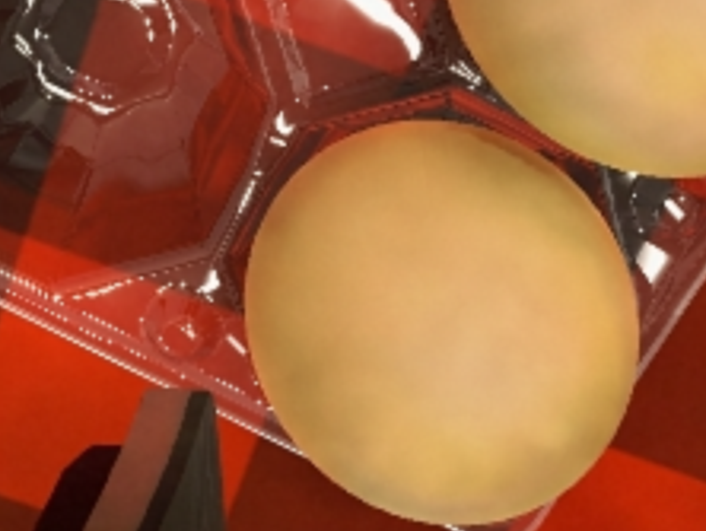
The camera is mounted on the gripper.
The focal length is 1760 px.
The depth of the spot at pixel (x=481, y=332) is 0.180 m.
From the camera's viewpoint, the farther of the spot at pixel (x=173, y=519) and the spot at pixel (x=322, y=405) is the spot at pixel (x=322, y=405).
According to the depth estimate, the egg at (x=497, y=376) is 0.179 m from the camera.
